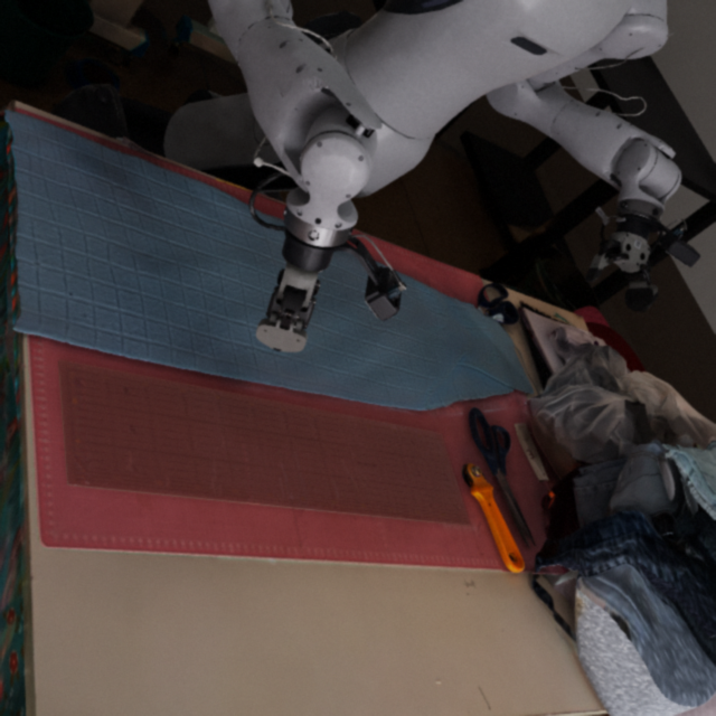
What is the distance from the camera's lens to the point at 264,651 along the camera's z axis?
37.88 inches

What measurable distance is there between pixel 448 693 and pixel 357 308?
1.903ft

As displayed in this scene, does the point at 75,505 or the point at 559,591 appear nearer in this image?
the point at 75,505

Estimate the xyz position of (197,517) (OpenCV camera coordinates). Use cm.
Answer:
(-17.5, 17.4, 99.9)

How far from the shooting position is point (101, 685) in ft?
2.717

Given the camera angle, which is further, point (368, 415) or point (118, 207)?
point (368, 415)

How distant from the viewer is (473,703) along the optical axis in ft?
3.667

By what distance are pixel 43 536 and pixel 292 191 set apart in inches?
17.49

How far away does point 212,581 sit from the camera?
38.11 inches

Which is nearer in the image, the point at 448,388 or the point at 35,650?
the point at 35,650

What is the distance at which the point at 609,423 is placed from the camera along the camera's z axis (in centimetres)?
144.9

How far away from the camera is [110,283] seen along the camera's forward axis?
3.608 feet

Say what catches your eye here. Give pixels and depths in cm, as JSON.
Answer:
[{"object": "pink cutting mat", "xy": [84, 511], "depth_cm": 91.3}, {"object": "dark blue denim jeans", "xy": [695, 593], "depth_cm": 124.6}, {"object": "clear quilting ruler", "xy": [125, 410], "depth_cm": 101.1}]

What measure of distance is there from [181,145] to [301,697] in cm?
122.6

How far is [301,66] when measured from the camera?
97.5cm

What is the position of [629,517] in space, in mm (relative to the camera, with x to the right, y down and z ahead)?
(375, 220, 1265)

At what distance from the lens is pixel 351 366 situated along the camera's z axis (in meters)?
1.318

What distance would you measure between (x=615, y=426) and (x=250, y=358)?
61.7cm
